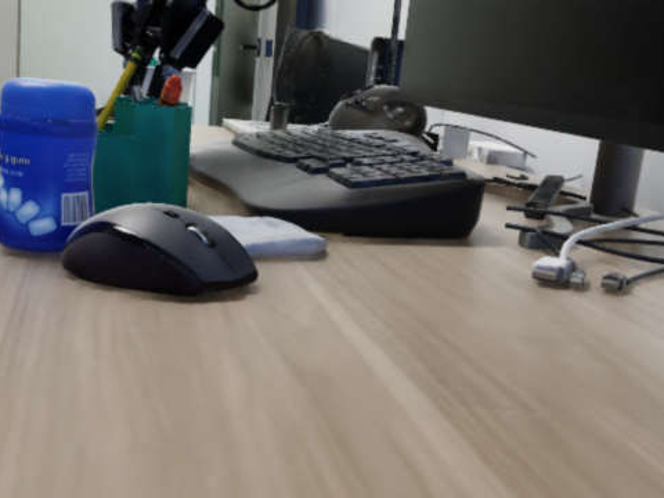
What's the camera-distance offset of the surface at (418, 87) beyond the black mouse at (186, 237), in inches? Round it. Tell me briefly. Around 25 inches deeper.
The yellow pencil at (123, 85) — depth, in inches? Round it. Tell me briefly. That's 29 inches.
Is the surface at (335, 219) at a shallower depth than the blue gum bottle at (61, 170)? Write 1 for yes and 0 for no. 0
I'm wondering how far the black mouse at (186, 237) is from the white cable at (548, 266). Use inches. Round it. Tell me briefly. Approximately 10 inches.
